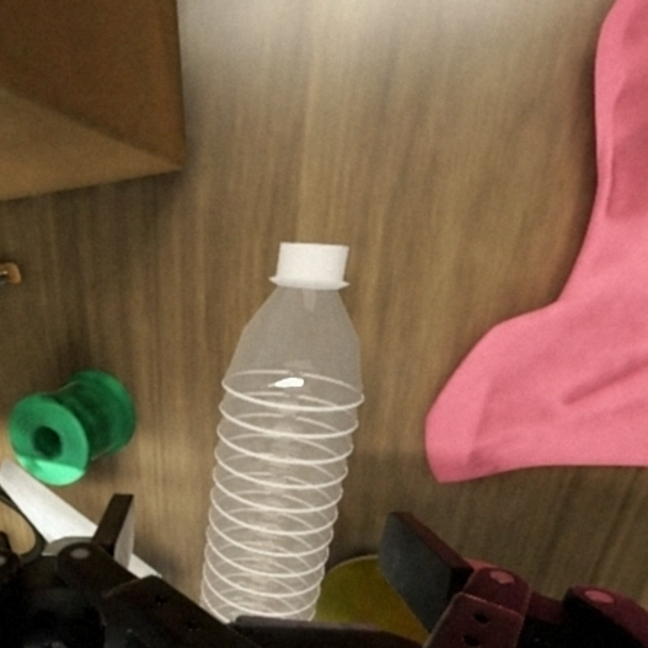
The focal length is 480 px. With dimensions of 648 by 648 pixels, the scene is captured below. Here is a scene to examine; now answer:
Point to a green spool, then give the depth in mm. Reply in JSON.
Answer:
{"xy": [53, 456], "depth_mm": 214}

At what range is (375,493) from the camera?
25.6cm

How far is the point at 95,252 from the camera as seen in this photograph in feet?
0.790

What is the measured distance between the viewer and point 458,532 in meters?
0.259

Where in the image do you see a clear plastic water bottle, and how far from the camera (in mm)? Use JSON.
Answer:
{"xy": [316, 390], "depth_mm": 192}

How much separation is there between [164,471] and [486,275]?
0.589 ft

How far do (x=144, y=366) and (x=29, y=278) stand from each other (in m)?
0.080

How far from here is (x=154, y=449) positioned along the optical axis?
9.94 inches

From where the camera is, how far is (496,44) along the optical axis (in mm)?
238

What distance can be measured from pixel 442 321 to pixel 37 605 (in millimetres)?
206

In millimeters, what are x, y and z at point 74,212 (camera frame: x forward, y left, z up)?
(239, 129, 56)

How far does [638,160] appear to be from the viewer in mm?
225

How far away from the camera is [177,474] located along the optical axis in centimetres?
25.4

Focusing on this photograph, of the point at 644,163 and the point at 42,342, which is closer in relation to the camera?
the point at 644,163

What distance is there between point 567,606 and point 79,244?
0.243m

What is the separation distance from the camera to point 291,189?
0.241 metres

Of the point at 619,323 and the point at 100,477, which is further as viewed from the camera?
the point at 100,477

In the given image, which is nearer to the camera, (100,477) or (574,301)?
(574,301)

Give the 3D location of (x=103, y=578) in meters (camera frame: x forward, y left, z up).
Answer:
(0.082, 0.045, -0.052)
